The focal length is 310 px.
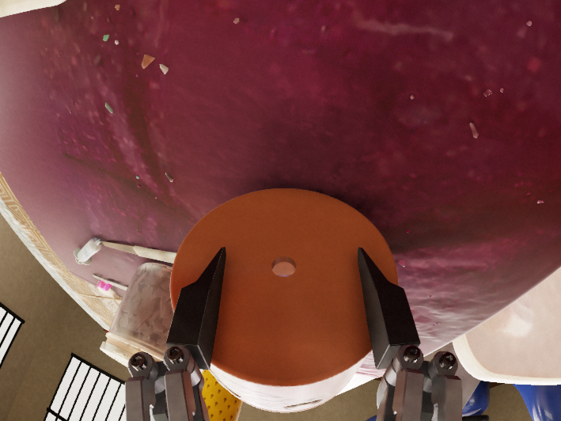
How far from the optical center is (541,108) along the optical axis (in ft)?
0.343

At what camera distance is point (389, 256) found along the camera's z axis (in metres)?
0.151

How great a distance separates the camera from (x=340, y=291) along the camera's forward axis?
13.8 centimetres

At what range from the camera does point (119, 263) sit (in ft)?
1.207

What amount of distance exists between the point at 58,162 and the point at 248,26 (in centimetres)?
23.2

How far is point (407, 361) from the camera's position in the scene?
0.087m

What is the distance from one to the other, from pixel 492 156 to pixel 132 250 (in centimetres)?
33.8

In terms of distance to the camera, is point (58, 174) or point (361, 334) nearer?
point (361, 334)

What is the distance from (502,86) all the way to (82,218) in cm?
39.1

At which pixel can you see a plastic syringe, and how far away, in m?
(92, 248), 0.322 m

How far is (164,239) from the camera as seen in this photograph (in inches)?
11.13

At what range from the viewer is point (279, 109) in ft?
0.498

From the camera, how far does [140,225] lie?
0.277 meters

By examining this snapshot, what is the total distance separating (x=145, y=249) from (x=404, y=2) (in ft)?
1.003

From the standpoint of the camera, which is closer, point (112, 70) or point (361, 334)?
point (361, 334)

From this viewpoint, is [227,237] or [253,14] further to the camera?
[227,237]

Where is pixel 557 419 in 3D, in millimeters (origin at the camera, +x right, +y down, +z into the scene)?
(1155, 871, 697)

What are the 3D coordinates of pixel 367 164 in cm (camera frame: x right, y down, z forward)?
(4.7, -2.5, 16.2)
